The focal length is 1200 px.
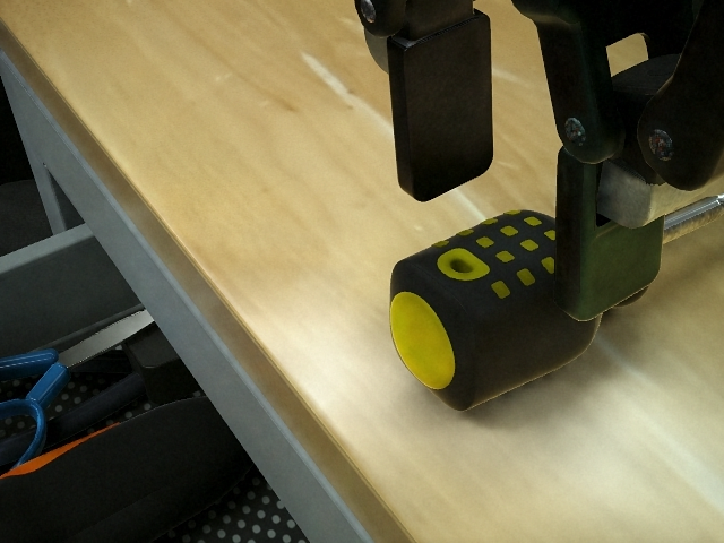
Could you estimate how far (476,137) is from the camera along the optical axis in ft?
0.838

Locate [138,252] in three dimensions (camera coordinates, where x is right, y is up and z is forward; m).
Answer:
(-0.066, 0.006, 0.355)

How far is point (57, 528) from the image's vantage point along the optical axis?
361 millimetres

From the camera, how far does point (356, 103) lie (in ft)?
1.168

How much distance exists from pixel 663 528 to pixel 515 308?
5.1 cm

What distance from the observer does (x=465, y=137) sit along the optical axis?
25.3 centimetres

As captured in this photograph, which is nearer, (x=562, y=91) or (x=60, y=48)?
(x=562, y=91)

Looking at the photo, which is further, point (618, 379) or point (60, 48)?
point (60, 48)

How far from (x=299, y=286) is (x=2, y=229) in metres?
1.643

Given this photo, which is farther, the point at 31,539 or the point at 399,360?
the point at 31,539

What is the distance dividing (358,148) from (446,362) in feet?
0.371

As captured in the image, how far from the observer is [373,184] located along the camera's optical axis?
323 millimetres

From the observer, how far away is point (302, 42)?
0.388 m

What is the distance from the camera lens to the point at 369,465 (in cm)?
24.8

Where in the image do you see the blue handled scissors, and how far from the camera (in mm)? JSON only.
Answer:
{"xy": [44, 360], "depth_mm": 435}

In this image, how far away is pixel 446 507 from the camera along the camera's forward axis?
0.778 ft

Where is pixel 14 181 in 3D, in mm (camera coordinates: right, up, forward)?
(-563, 145, 1938)

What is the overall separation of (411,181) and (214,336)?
8.6cm
